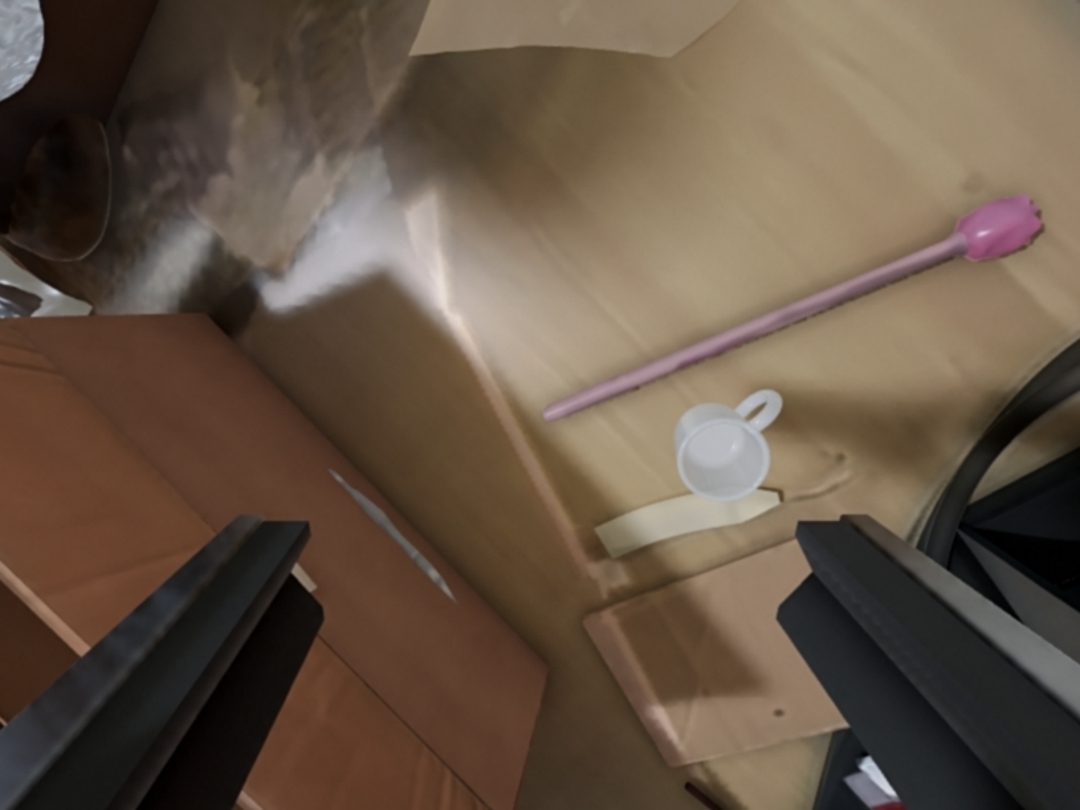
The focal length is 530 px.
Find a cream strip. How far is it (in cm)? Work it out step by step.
Pixel: (701, 515)
Endpoints: (600, 540), (773, 491)
Apparent size = sqrt((773 - 600)^2 + (540 - 491)^2) = 180 px
Actual size: about 8.6 cm
Depth = focal length * actual size / apparent size = 530 * 8.6 / 180 = 25.3 cm
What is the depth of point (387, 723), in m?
0.201
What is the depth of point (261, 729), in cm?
7.1
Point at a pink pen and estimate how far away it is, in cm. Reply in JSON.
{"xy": [991, 237], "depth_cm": 19.7}
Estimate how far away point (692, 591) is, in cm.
27.1
